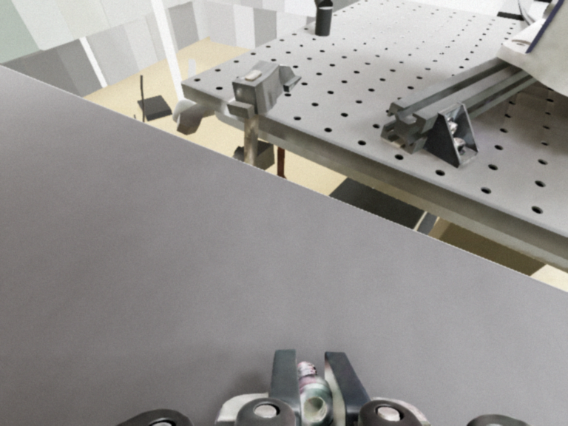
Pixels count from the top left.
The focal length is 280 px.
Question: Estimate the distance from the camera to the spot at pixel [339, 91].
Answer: The spot at pixel [339, 91] lies at roughly 27.9 centimeters from the camera.

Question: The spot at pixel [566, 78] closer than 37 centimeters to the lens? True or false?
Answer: True.

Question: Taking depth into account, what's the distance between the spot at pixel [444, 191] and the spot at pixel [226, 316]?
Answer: The distance from the spot at pixel [444, 191] to the spot at pixel [226, 316] is 16.1 centimeters.

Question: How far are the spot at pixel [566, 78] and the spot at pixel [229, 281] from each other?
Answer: From the spot at pixel [566, 78] to the spot at pixel [229, 281] it is 27.8 centimeters.

